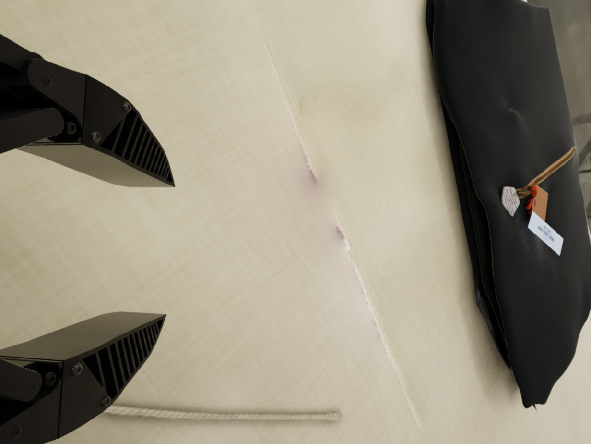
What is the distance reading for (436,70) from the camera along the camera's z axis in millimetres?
489

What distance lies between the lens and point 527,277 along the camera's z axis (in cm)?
55.1

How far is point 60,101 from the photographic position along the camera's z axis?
0.343 feet

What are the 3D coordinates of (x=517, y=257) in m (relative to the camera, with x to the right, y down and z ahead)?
(0.322, 0.051, 0.533)

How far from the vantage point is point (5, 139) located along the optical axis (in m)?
0.088

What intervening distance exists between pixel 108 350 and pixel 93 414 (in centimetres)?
2.0

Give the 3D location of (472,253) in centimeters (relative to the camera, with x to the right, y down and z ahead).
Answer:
(26.4, 4.7, 54.7)

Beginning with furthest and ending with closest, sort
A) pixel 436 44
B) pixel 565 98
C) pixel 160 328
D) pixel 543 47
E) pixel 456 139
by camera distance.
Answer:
pixel 565 98
pixel 543 47
pixel 456 139
pixel 436 44
pixel 160 328

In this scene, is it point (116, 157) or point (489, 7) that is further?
point (489, 7)

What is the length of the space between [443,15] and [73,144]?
512 millimetres

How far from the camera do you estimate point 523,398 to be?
23.53 inches

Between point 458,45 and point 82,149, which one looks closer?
point 82,149

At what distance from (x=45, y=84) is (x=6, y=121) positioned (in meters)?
0.017

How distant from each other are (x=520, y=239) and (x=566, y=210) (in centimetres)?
21.2

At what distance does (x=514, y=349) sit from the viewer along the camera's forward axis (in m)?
0.517

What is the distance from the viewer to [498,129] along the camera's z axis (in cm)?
52.2

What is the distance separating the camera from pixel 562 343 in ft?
2.013
